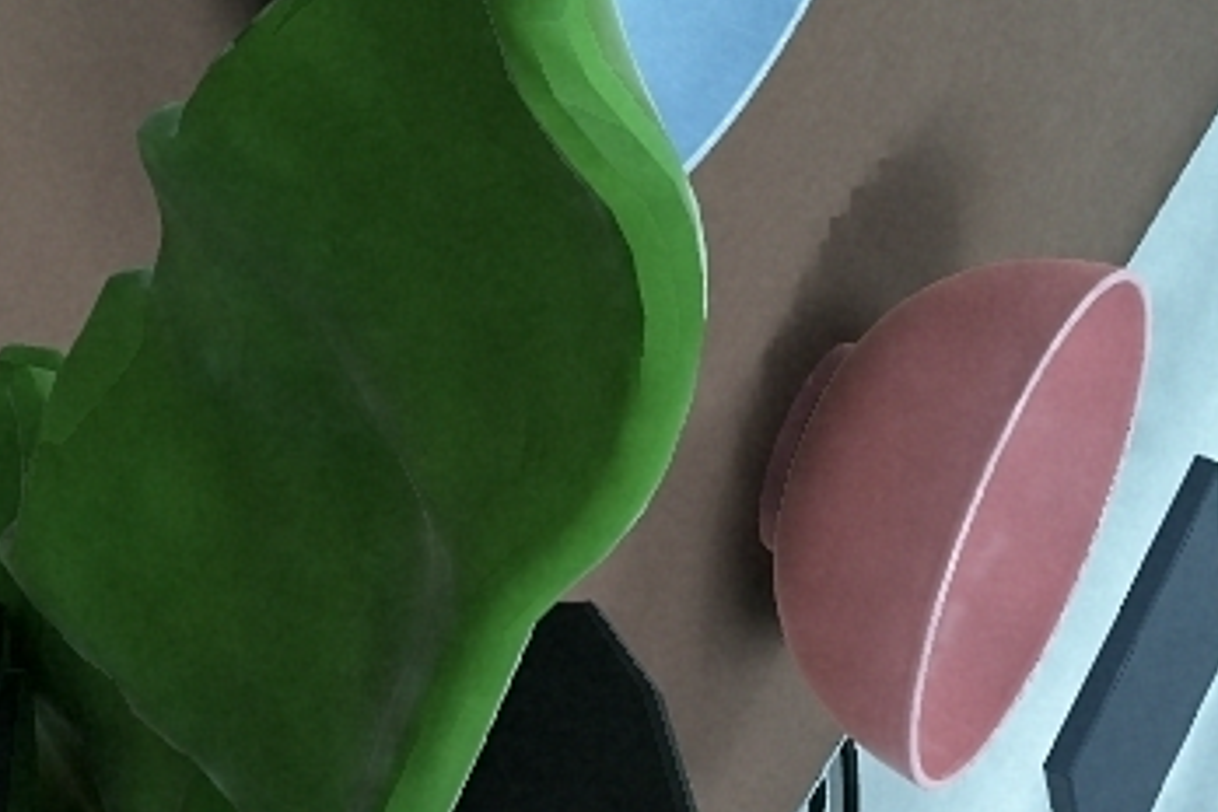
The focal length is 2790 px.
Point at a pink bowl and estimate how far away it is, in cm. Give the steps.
Pixel: (936, 526)
Endpoints: (841, 727), (1029, 259)
Size in the image = √((1029 − 841)² + (727 − 259)²) = 504 px
Real size ≈ 11.7 cm
Distance from the camera = focal length × real size ÷ size in the image = 2790 × 11.7 ÷ 504 = 64.8 cm
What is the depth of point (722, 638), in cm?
69.3
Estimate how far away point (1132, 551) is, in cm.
110.7
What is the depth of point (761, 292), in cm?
63.0
